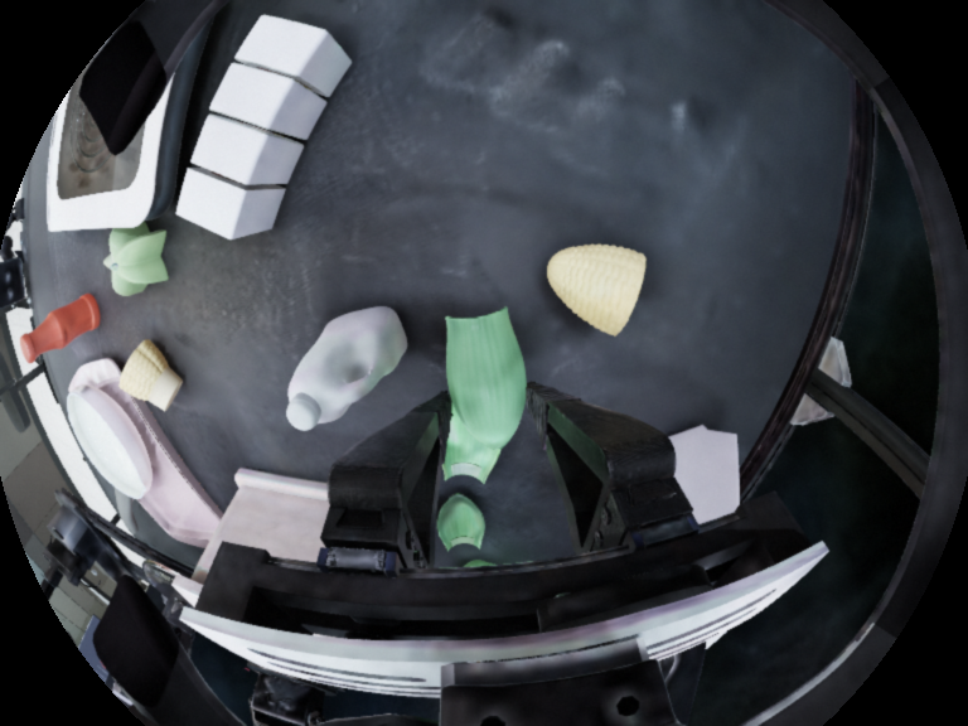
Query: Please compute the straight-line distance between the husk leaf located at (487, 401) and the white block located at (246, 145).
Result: My estimate is 14.3 cm.
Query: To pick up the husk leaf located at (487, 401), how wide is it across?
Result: About 3.3 cm.
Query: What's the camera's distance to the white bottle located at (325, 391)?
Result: Approximately 10.8 cm.
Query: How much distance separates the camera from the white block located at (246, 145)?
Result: It's about 8.8 cm away.
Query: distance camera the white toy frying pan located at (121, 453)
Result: Maybe 19.2 cm.
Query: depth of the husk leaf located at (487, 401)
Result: That's 14.1 cm.
